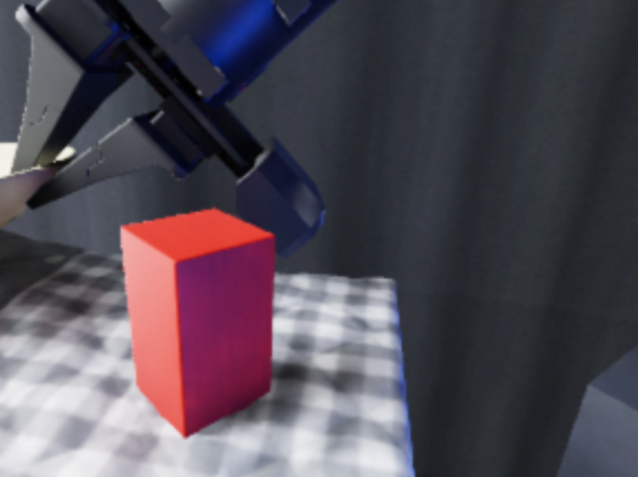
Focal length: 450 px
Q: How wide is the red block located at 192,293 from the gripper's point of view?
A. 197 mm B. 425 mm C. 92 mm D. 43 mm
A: D.
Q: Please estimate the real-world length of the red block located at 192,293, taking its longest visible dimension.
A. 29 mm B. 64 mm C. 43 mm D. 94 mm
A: B.
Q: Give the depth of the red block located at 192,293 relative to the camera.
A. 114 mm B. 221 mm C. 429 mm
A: A.
